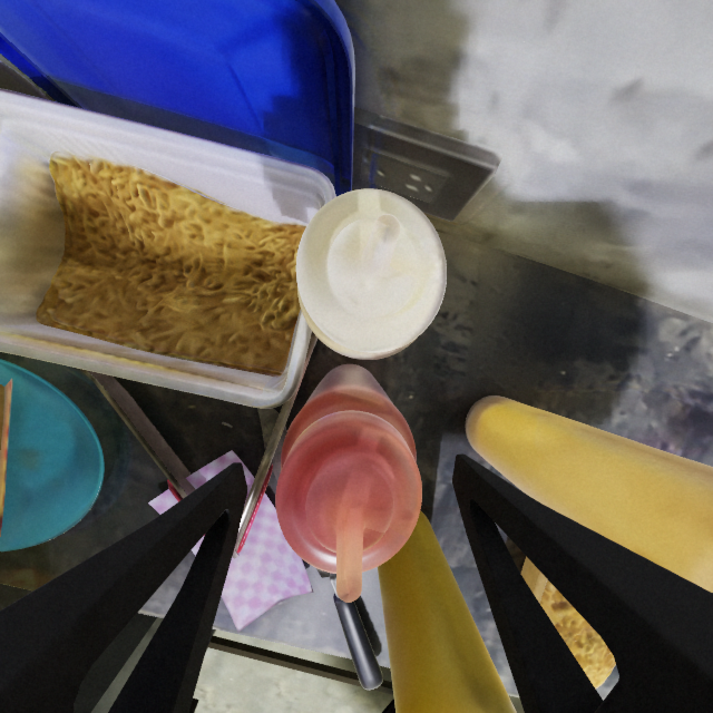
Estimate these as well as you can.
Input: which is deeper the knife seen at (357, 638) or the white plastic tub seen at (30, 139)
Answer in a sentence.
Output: Between the knife seen at (357, 638) and the white plastic tub seen at (30, 139), the object deeper in the scene is the knife.
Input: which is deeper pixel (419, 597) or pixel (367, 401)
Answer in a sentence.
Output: Between pixel (419, 597) and pixel (367, 401), the object deeper in the scene is pixel (419, 597).
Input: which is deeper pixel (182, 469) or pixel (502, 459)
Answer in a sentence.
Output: Between pixel (182, 469) and pixel (502, 459), the object deeper in the scene is pixel (182, 469).
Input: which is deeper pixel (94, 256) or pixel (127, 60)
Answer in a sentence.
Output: Between pixel (94, 256) and pixel (127, 60), the object deeper in the scene is pixel (94, 256).
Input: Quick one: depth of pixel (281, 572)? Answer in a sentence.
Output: The estimated depth of pixel (281, 572) from the camera is 30.1 cm.
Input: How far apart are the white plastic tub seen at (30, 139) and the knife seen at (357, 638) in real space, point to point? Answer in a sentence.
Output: The distance from the white plastic tub seen at (30, 139) to the knife seen at (357, 638) is 52.9 cm.
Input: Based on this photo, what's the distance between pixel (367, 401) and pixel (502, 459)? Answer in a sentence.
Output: In the real scene, pixel (367, 401) and pixel (502, 459) are separated by 17.1 cm, point to point.
